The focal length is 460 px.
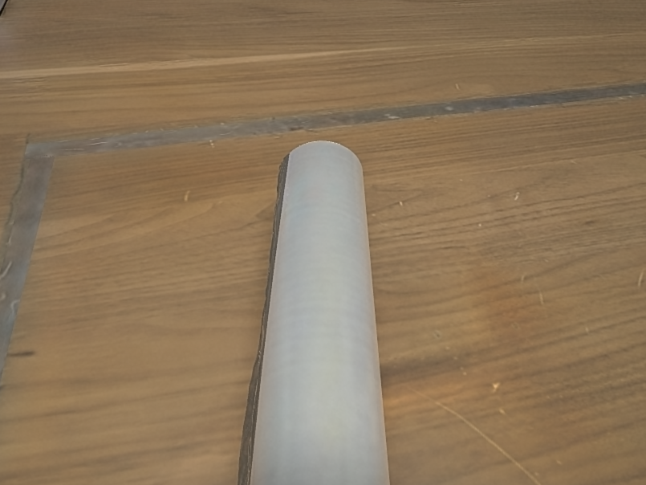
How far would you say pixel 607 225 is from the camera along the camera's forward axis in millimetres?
309

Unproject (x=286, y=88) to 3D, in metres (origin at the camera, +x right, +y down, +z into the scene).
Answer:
(-0.031, -0.129, 0.385)

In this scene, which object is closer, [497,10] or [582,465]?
[582,465]

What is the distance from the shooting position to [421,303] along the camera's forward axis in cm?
26.1

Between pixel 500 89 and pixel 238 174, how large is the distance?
24.7 centimetres

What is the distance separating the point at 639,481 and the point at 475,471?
7.5cm

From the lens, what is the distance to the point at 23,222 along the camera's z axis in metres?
0.279

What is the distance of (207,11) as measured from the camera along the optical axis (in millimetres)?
460

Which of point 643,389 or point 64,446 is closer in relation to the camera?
point 64,446

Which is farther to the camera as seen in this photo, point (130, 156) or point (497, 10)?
point (497, 10)

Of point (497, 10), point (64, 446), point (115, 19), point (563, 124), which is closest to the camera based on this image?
point (64, 446)

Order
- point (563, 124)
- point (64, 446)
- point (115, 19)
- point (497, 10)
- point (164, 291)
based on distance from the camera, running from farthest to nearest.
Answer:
1. point (497, 10)
2. point (115, 19)
3. point (563, 124)
4. point (164, 291)
5. point (64, 446)

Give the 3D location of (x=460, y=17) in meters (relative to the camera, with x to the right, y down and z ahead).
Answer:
(0.145, -0.238, 0.486)

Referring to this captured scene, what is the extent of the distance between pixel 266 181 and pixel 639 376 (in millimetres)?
245

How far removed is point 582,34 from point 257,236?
0.421 meters

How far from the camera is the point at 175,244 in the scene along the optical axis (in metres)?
0.276

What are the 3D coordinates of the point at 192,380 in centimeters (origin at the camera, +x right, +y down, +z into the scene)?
(-6.4, 6.8, 22.5)

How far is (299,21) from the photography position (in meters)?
0.459

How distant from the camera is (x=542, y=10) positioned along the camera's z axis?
50.7 centimetres

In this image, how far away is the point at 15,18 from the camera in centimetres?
42.9

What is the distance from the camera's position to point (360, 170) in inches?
9.60

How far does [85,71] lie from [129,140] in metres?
0.105

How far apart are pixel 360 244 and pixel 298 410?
81 mm
